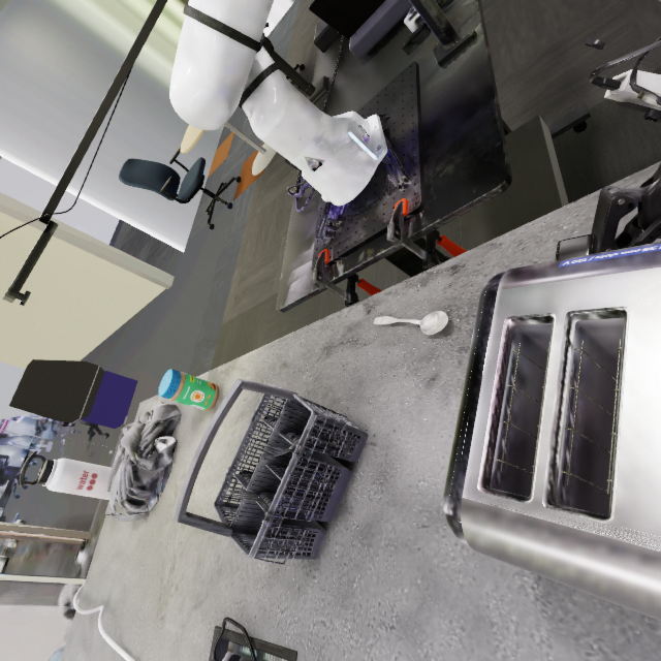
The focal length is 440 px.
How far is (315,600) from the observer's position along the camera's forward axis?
24.80 inches

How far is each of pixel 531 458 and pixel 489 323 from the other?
118 mm

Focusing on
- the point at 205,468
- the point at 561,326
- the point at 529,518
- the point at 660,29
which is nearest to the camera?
the point at 529,518

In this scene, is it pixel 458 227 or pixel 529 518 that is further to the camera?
pixel 458 227

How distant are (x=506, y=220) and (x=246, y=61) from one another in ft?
3.674

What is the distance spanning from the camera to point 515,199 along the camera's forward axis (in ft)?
4.978

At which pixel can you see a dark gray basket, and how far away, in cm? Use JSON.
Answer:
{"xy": [288, 481], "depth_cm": 60.4}

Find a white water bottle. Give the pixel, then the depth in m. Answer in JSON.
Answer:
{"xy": [88, 479], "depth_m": 1.264}

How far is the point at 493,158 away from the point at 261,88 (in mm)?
418

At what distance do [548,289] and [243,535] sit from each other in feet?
1.813

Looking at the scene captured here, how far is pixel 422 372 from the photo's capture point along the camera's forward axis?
64.7 centimetres

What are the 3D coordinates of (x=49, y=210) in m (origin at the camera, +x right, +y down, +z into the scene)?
(-0.715, -0.306, 1.108)

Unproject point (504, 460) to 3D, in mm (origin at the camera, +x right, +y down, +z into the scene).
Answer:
(135, 101, 339)

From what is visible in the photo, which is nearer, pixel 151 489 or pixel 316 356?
pixel 316 356

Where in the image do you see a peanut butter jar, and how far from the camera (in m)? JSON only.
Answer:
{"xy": [195, 395], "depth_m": 1.075}

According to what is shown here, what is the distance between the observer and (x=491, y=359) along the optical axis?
0.353m

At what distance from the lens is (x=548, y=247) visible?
22.47 inches

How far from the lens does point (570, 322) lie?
0.319 m

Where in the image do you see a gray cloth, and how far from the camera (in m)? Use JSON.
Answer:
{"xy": [144, 474], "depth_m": 1.183}

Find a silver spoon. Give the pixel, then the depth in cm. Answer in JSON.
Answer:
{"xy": [430, 321], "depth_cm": 67.2}

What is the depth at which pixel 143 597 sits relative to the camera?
39.59 inches

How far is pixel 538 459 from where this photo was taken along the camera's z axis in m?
0.296
